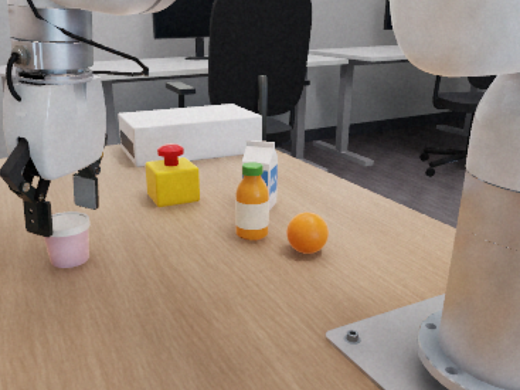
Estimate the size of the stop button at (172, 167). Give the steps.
Real size: about 9.3 cm
Edges: (172, 143), (172, 205)
Apparent size = 205 - 143 = 62 px
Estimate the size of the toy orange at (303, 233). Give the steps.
Real size: about 4.9 cm
Edges: (286, 233), (328, 233)
Apparent size = 328 - 286 = 42 px
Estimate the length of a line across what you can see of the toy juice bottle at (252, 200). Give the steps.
Real size: about 9.8 cm
Edges: (252, 161), (252, 239)
Apparent size = 239 - 161 = 78 px
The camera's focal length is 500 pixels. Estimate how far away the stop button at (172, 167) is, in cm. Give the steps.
Depth = focal length * real size / apparent size = 500 * 9.3 / 62 = 75.0 cm
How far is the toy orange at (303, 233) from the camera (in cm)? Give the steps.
Depth = focal length * real size / apparent size = 500 * 4.9 / 42 = 58.3 cm
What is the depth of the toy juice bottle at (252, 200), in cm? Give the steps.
Depth = focal length * real size / apparent size = 500 * 9.8 / 78 = 62.8 cm
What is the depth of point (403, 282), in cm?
53.8
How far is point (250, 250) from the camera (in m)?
0.62
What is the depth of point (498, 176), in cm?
31.0
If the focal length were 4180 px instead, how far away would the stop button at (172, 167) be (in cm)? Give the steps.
Depth = focal length * real size / apparent size = 4180 * 9.3 / 62 = 627.0 cm
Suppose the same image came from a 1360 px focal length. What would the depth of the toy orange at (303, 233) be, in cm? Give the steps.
Depth = focal length * real size / apparent size = 1360 * 4.9 / 42 = 158.7 cm
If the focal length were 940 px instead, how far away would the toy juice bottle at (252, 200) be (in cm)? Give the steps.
Depth = focal length * real size / apparent size = 940 * 9.8 / 78 = 118.1 cm
